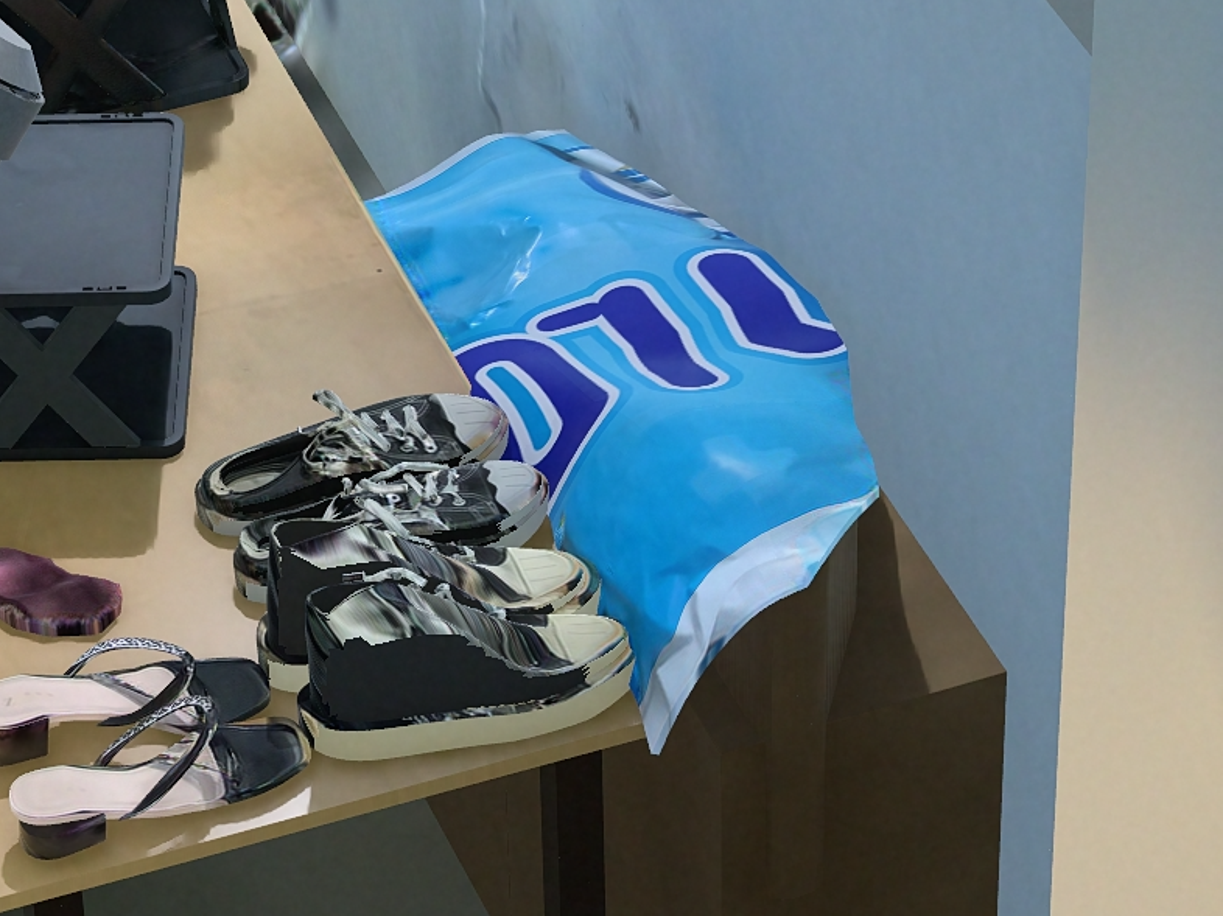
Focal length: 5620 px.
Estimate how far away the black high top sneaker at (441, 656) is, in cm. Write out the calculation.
Physical size ~ 26.3 cm
Edges: (309, 674), (626, 631)
Apparent size = sqrt((626 - 309)**2 + (674 - 631)**2) = 320 px
Depth = focal length * physical size / apparent size = 5620 * 26.3 / 320 = 461.9 cm
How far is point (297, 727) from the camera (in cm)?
442.2
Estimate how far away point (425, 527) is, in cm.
454.8
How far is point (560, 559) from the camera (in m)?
4.522
